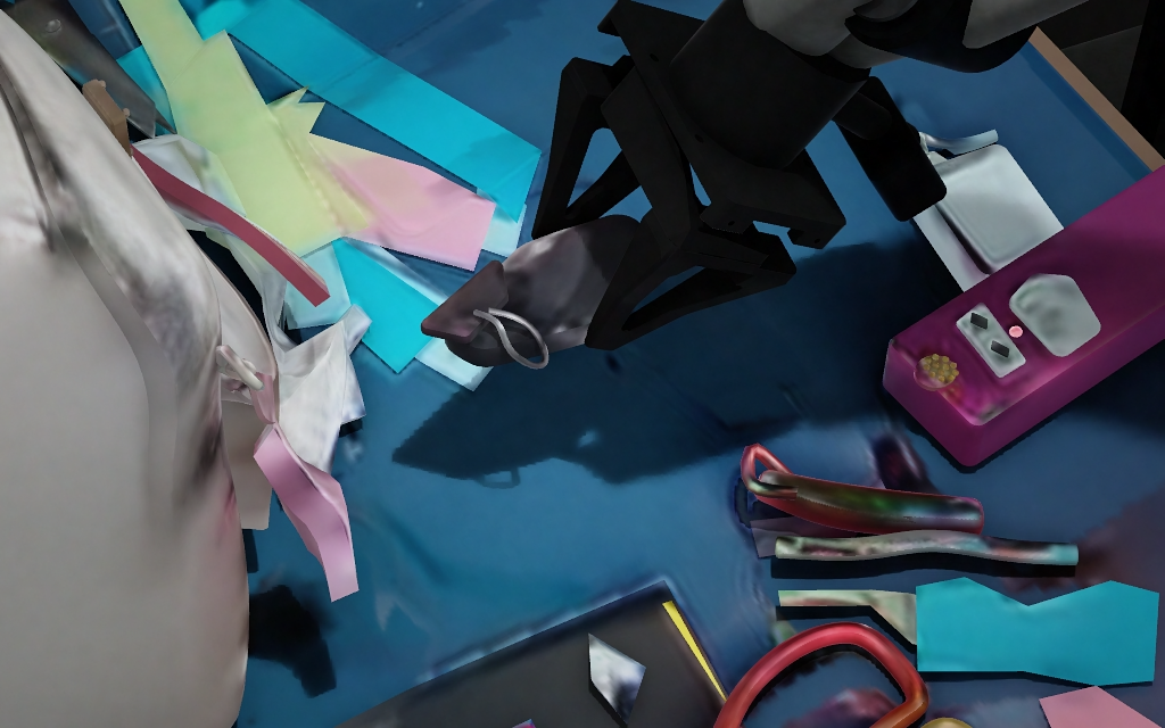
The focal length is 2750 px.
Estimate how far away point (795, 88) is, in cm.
95.3
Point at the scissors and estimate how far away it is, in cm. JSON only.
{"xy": [757, 679], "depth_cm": 102.1}
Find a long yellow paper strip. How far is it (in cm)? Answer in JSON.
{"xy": [251, 155], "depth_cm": 117.0}
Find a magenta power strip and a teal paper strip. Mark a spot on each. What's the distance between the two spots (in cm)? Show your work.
Magenta power strip: at (1035, 330), depth ≈ 108.4 cm
Teal paper strip: at (964, 637), depth ≈ 103.7 cm
Difference in the image plane ≈ 12.2 cm
Depth difference = 108.4 − 103.7 = 4.7 cm
Distance = √(difference in the image plane² + depth difference²) = √(12.2² + 4.7²) = 13.1 cm
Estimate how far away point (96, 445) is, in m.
0.882
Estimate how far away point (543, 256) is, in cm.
104.3
